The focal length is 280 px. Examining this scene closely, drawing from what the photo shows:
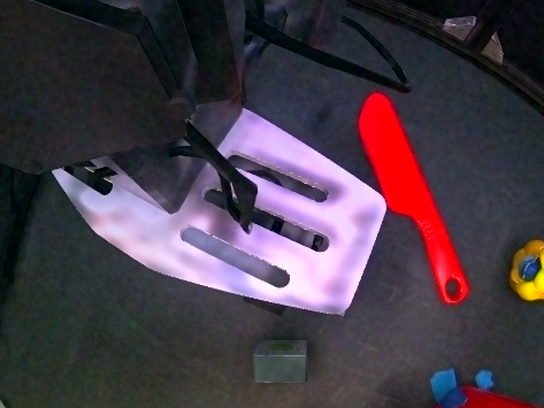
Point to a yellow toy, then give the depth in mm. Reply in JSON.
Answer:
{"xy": [534, 283], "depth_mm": 147}

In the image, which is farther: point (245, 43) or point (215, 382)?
point (215, 382)

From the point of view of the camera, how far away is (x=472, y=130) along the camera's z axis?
216 mm

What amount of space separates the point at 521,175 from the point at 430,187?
4.47 inches

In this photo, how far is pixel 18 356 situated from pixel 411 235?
511mm

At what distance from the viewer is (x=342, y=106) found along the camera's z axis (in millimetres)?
236

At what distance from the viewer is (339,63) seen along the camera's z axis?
96mm

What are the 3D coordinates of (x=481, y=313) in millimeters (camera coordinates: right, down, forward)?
(182, 94, 183)

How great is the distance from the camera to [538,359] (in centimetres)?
15.9

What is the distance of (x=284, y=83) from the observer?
0.248 meters

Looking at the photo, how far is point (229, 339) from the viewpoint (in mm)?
211

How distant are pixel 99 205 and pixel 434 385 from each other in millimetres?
269

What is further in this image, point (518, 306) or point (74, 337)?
point (74, 337)

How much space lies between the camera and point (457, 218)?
20.3 centimetres

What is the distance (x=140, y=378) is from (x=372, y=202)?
0.264 metres

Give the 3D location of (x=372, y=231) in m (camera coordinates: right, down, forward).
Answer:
(0.031, 0.009, 0.084)

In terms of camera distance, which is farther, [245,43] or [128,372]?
[128,372]

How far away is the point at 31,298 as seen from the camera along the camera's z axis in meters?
0.250

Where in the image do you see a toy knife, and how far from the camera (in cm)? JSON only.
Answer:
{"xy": [418, 205], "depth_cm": 20.6}
